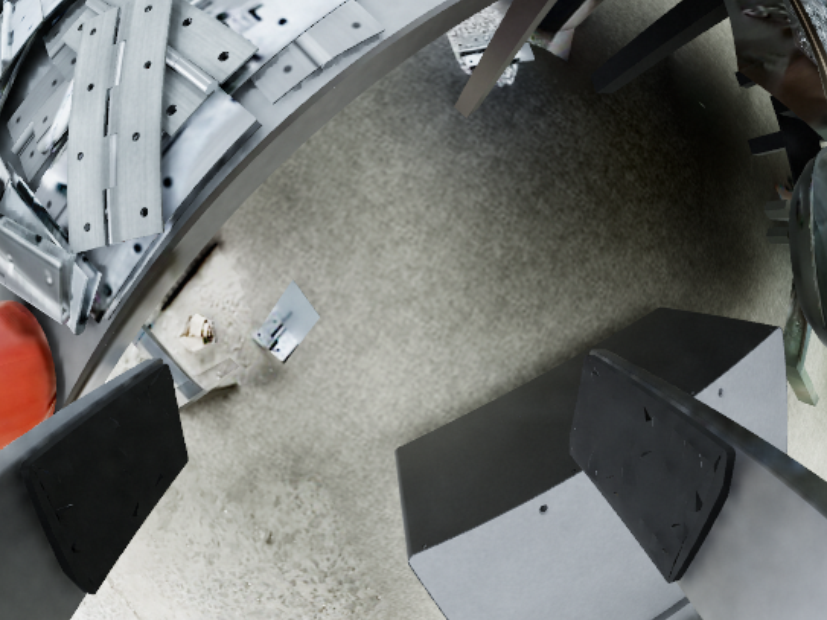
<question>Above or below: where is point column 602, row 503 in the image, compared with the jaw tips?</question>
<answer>Below.</answer>
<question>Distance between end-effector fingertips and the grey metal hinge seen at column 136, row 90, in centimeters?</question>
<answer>17.7 cm.</answer>
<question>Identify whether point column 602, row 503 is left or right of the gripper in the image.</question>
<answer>Right.</answer>
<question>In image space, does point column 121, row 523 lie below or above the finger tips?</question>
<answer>Below.</answer>
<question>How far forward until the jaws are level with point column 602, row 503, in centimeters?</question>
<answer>21.8 cm.</answer>
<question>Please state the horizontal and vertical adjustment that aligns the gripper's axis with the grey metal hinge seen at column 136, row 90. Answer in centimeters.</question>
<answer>Left 10.8 cm, then up 11.2 cm.</answer>
